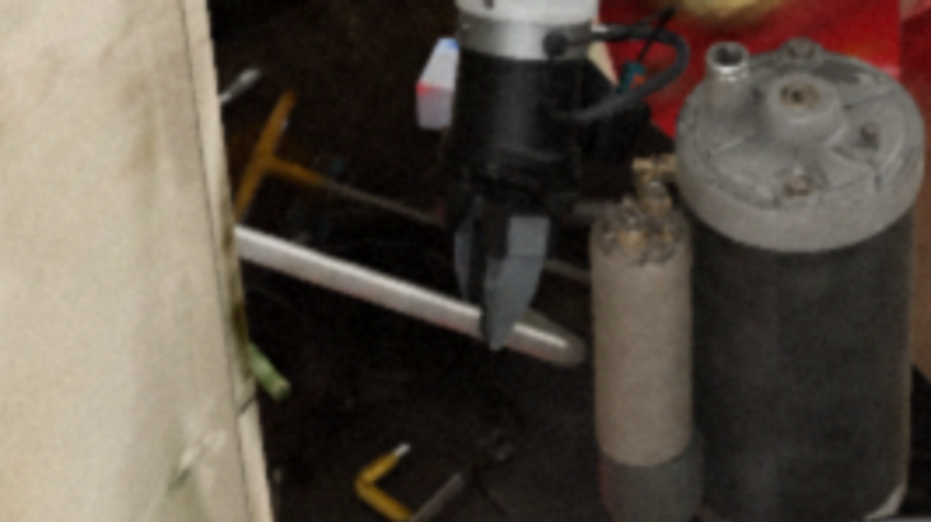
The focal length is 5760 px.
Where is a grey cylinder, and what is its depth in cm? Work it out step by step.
Location: (691, 310)
Opposite edges: (595, 336), (912, 336)
Span in the image = 912 − 595 = 317 px
Real span ≈ 18.0 cm
Distance from the camera = focal length × real span / span in the image = 5760 × 18.0 / 317 = 327.1 cm
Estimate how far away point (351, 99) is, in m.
3.74
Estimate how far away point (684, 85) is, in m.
4.47
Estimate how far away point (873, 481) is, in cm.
326.4
